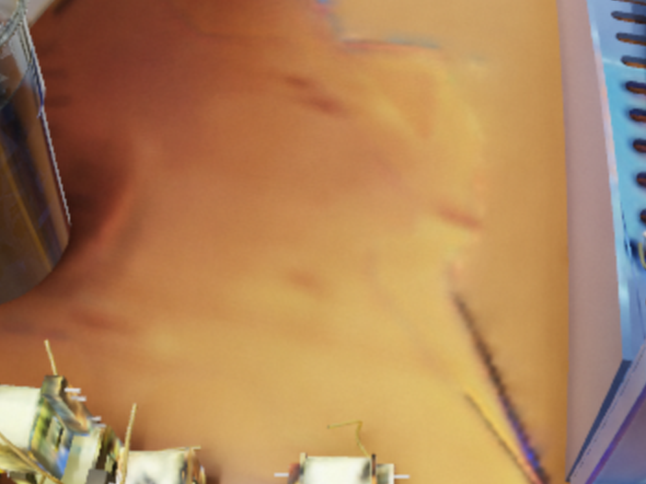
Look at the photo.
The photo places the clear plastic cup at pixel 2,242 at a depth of 150 millimetres.
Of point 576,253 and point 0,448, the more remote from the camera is point 576,253.
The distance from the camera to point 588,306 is 127 millimetres.
